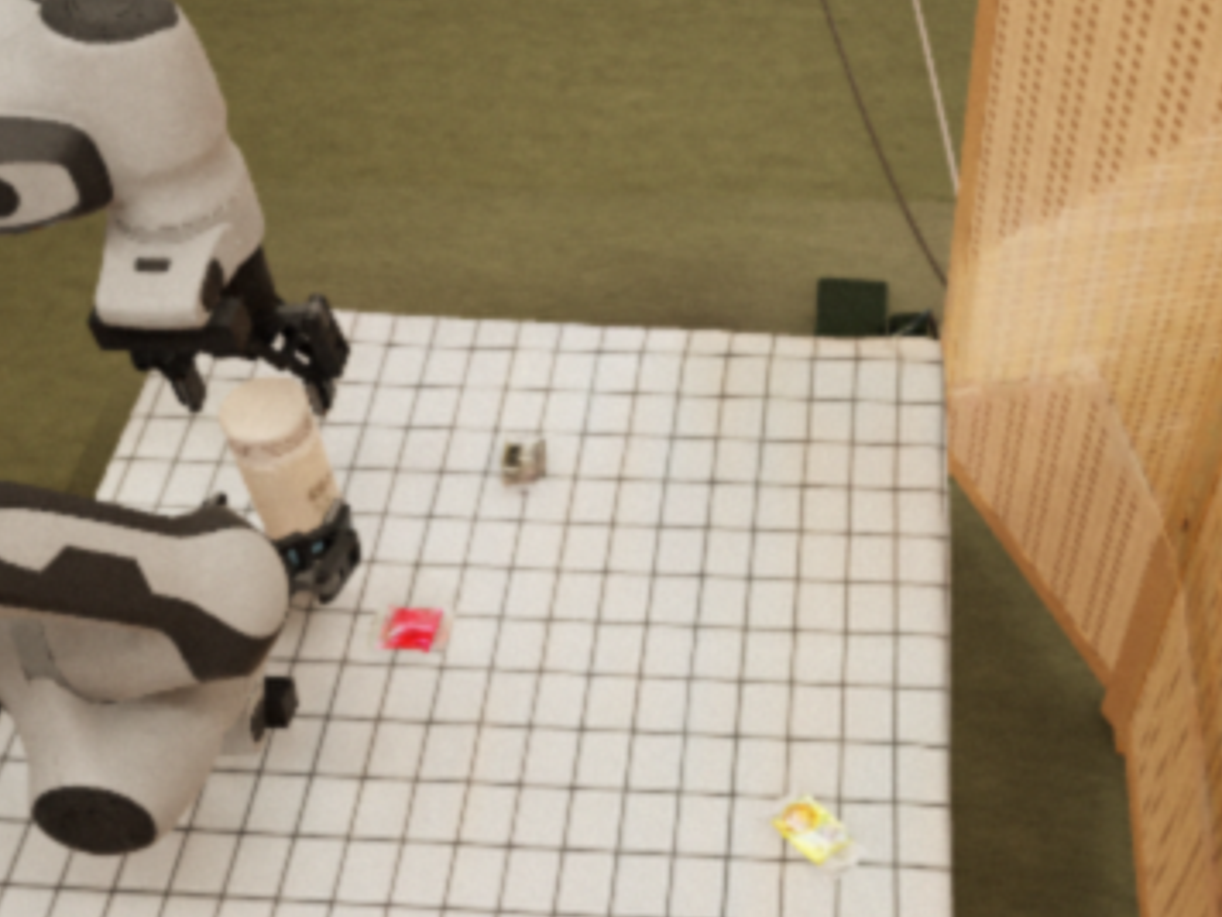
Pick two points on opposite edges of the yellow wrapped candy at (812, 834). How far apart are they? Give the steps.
True span: about 7.0 cm
Edge pixels: (776, 801), (848, 868)
Span in pixels = sqrt((848 - 776)^2 + (868 - 801)^2) = 98 px
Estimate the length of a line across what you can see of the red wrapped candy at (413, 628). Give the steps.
True span: about 6.2 cm
Edge pixels: (370, 624), (449, 632)
Span in pixels = sqrt((449 - 370)^2 + (632 - 624)^2) = 79 px
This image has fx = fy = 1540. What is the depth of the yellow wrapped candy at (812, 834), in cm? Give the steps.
Depth = focal length * true span / span in pixels = 1540 * 7.0 / 98 = 110.0 cm
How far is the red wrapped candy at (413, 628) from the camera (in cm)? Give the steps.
Depth = focal length * true span / span in pixels = 1540 * 6.2 / 79 = 120.9 cm
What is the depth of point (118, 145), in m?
0.883
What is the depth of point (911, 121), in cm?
275.2
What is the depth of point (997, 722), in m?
1.954
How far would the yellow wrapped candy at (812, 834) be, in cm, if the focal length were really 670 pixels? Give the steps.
Depth = focal length * true span / span in pixels = 670 * 7.0 / 98 = 47.9 cm
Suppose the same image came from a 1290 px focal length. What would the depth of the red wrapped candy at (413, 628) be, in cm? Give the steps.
Depth = focal length * true span / span in pixels = 1290 * 6.2 / 79 = 101.2 cm
